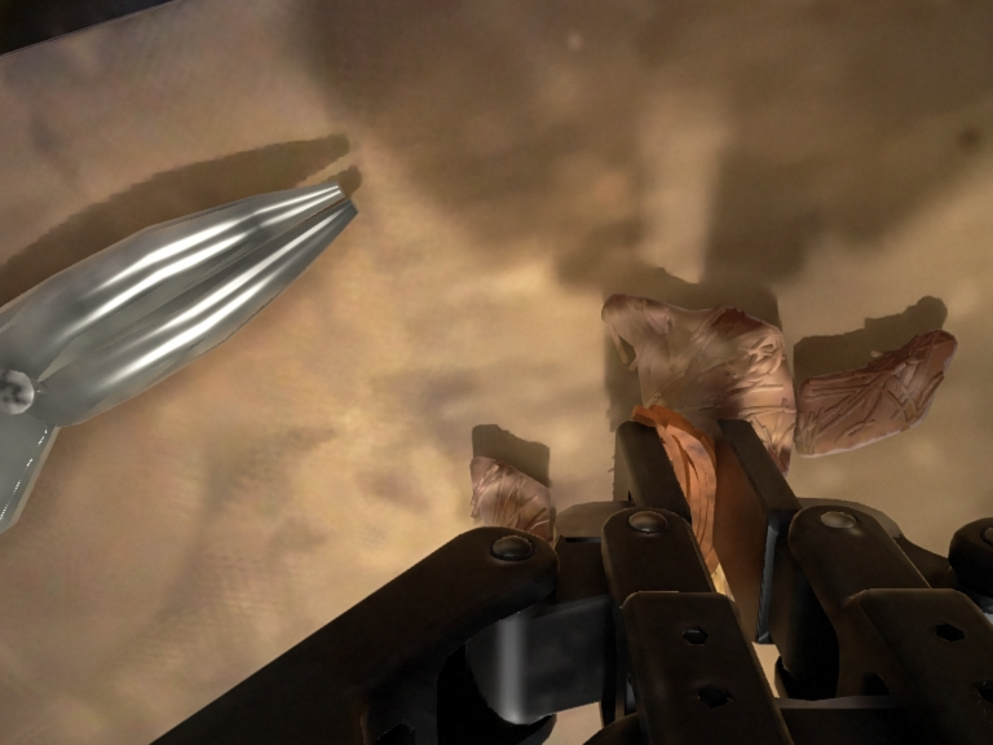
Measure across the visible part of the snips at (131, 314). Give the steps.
Real size ~ 2.5 cm
Endpoints: (84, 258), (179, 370)
Size in the image = sqrt((179 - 84)**2 + (370 - 258)**2) = 147 px
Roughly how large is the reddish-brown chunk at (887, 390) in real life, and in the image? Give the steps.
Real size ~ 2.9 cm
Endpoints: (796, 425), (947, 368)
Size in the image = sqrt((947 - 796)**2 + (425 - 368)**2) = 161 px
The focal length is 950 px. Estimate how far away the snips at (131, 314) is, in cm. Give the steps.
Depth = focal length * real size / size in the image = 950 * 2.5 / 147 = 16.2 cm
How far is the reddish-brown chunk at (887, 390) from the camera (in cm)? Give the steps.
Depth = focal length * real size / size in the image = 950 * 2.9 / 161 = 17.1 cm
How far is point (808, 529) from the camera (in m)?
0.119
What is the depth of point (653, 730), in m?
0.080
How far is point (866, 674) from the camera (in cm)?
9.6
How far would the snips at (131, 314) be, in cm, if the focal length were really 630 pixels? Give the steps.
Depth = focal length * real size / size in the image = 630 * 2.5 / 147 = 10.7 cm
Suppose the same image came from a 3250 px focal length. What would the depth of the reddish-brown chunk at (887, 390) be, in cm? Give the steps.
Depth = focal length * real size / size in the image = 3250 * 2.9 / 161 = 58.5 cm
